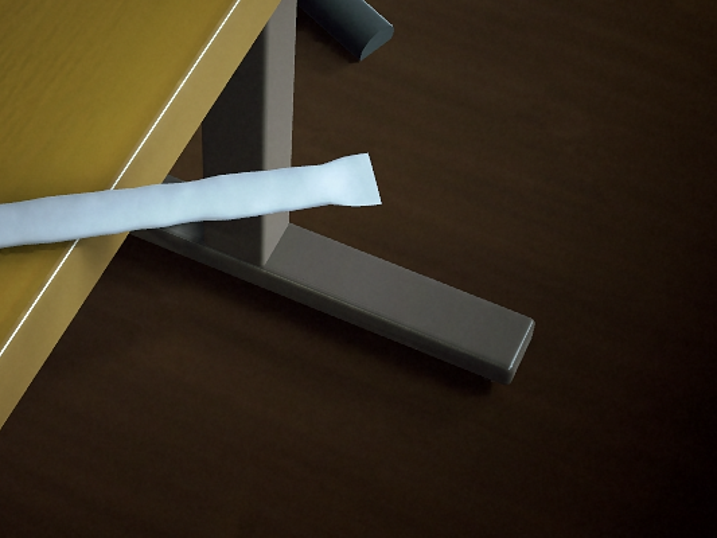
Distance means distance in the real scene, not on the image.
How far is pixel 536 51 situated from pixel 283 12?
430mm

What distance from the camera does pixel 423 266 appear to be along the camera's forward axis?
55.96 inches

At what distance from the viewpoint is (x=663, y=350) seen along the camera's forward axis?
1.388m

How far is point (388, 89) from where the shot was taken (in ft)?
4.994

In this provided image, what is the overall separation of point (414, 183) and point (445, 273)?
9.0cm

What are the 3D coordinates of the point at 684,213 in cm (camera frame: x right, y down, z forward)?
(25.9, -4.4, 146.3)

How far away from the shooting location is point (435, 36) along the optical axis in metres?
1.558

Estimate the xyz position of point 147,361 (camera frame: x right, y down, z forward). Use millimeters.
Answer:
(-156, 68, 1361)

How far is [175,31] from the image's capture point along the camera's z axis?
1.848ft

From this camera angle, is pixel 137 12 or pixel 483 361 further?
pixel 483 361

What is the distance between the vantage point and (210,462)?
4.315 feet

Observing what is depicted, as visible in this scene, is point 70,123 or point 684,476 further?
point 684,476

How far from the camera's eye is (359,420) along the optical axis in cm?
134.1

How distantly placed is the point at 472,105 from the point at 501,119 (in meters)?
0.026

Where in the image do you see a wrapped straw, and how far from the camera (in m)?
(281, 184), 0.522 m

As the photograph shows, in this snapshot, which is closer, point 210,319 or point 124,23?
point 124,23

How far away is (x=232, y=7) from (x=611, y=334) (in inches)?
34.05

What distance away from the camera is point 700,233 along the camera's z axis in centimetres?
145.2
